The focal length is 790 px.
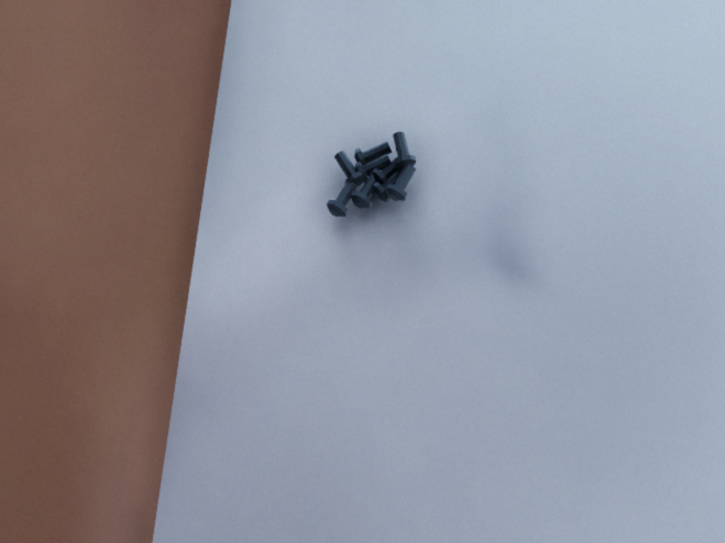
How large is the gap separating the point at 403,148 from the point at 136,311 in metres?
0.077

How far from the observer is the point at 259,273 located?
198 millimetres

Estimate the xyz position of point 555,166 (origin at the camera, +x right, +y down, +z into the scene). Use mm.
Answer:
(50, -27, 201)

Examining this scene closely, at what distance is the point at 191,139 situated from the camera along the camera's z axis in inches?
8.76

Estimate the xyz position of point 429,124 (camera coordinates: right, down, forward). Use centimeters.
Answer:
(1.9, -3.9, 21.1)

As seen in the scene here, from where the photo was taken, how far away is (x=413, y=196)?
0.663 ft

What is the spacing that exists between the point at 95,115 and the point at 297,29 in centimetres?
6.0

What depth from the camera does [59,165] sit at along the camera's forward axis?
224 mm

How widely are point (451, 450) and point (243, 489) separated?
0.153 feet

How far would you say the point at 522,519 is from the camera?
0.164 meters

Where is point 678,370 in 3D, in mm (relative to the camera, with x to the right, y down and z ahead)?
(73, 23, 173)

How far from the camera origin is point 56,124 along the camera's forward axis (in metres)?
0.230

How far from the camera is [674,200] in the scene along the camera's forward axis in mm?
192

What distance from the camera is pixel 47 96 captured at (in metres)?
0.235

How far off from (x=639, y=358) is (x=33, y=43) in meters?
0.190

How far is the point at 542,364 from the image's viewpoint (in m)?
0.178
